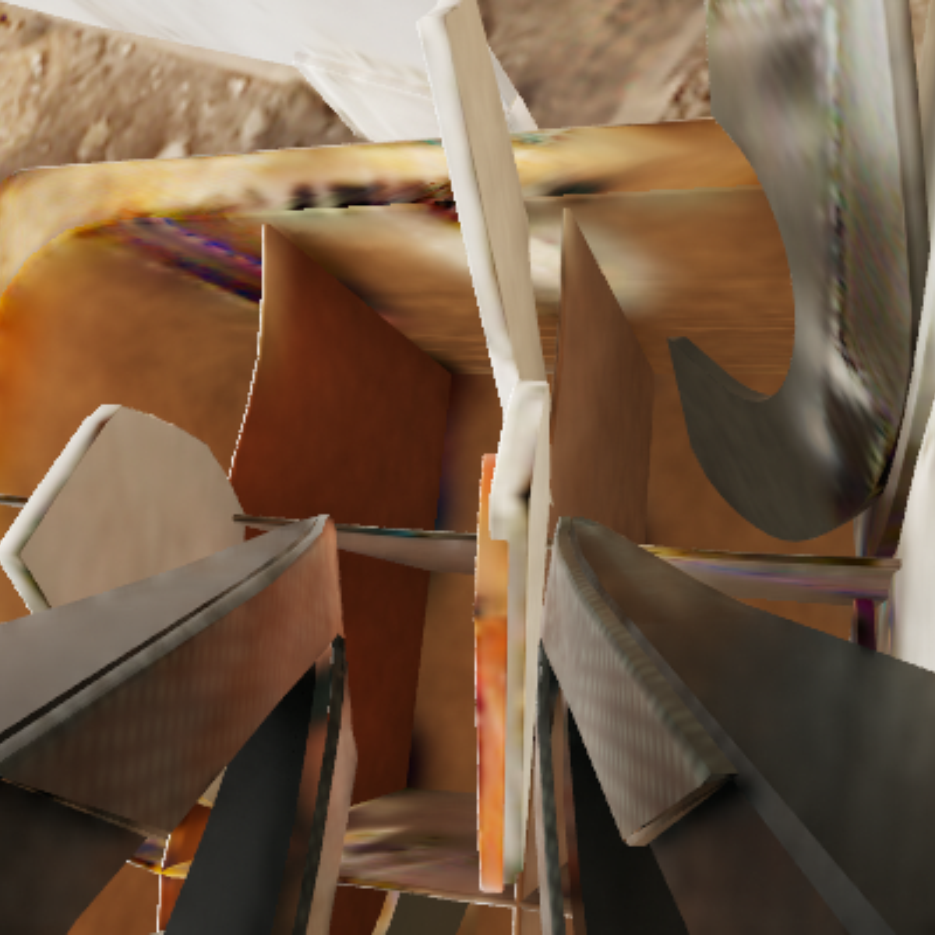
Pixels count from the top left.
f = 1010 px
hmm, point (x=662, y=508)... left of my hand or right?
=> right
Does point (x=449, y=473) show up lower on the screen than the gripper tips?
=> no
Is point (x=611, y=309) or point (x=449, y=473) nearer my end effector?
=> point (x=611, y=309)
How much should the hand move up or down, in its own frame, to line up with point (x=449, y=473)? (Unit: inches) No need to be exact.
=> 3 in down
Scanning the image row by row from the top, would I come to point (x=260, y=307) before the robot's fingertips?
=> yes
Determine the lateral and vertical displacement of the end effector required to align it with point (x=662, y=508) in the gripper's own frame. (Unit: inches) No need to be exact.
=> 2 in right; 3 in down
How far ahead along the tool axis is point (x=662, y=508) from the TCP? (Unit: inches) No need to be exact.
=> approx. 6 in
